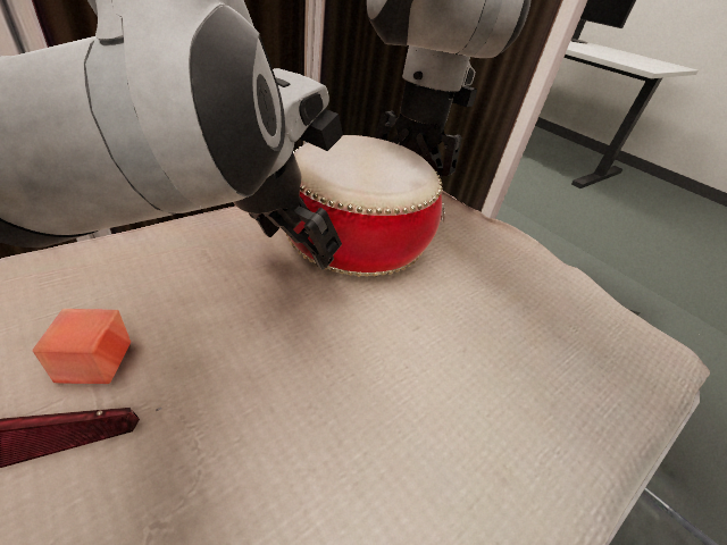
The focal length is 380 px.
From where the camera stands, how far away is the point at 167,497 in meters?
0.298

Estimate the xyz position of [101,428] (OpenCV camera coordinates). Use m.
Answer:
(-0.220, 0.131, 0.320)

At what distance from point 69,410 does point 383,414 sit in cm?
28.4

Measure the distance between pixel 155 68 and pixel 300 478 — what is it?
0.309 metres

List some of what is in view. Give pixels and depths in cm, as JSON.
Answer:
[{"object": "orange red block", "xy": [86, 359], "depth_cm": 33.6}]

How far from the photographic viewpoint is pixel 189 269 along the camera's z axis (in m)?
0.497

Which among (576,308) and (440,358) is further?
(576,308)

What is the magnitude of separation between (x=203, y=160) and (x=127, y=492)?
27.4 centimetres

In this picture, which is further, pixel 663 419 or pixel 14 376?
pixel 663 419

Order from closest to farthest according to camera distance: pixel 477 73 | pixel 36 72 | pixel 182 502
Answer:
pixel 36 72
pixel 182 502
pixel 477 73

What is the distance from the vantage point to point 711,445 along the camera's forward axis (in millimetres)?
1184

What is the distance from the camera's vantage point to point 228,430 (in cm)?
34.4

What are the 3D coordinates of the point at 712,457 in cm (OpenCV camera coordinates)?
(106.1, 56.0, 115.4)

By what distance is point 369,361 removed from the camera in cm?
42.4

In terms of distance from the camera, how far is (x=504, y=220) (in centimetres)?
210.4

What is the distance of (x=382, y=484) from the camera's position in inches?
12.88

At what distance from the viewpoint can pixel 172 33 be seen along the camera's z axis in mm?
175

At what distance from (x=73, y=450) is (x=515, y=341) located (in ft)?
1.527
